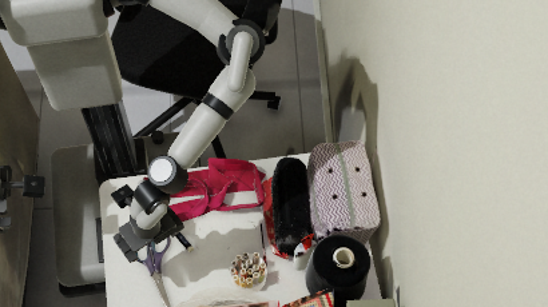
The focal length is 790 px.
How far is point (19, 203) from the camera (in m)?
2.26
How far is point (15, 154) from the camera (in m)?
2.24
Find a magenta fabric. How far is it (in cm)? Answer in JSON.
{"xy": [239, 174], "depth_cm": 189.2}
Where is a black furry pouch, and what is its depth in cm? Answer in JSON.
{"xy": [298, 214], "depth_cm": 173.1}
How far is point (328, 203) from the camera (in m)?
1.72
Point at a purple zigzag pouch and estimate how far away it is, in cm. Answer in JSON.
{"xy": [352, 198], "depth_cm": 171.6}
